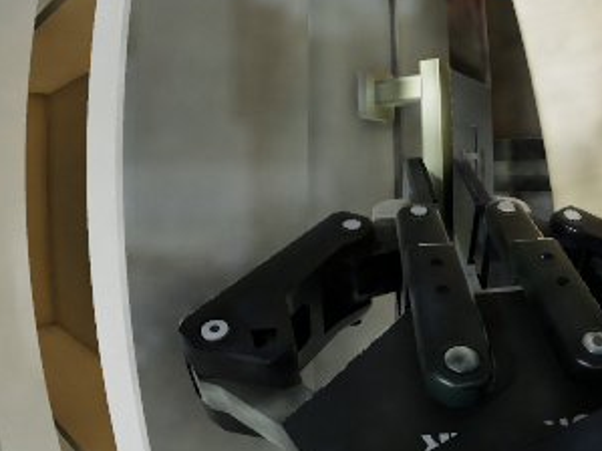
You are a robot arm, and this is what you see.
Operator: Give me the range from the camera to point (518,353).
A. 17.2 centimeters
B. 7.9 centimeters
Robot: B
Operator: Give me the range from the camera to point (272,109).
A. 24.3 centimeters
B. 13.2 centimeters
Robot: B
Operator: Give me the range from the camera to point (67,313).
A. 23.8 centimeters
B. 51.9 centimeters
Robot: B
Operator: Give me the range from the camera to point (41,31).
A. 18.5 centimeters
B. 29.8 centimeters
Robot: B
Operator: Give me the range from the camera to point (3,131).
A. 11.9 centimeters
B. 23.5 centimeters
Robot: B
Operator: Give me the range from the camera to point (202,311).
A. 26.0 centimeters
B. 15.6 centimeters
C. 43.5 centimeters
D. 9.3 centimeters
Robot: D
